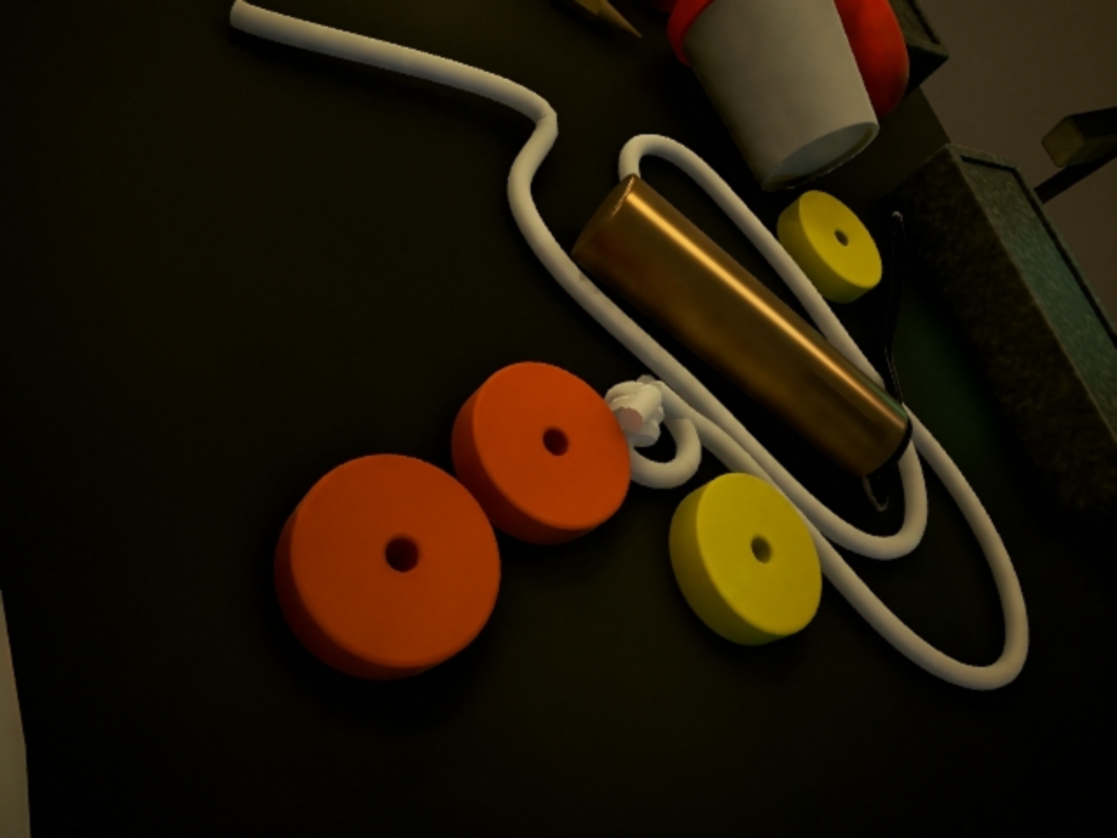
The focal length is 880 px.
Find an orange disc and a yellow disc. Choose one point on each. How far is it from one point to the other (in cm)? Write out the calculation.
Orange disc: pixel (543, 439), depth ≈ 16.9 cm
Yellow disc: pixel (749, 549), depth ≈ 17.9 cm
Gap in the image plane ≈ 4.7 cm
Depth gap = 17.9 - 16.9 = 1.0 cm
Total distance = √(gap in the image plane² + depth gap²) = √(4.7² + 1.0²) = 4.8 cm
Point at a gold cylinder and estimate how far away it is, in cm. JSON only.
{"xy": [803, 397], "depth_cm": 20.2}
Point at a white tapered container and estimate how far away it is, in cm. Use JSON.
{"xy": [805, 91], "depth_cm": 24.1}
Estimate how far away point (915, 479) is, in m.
0.232
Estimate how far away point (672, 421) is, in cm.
19.4
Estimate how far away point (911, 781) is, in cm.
18.8
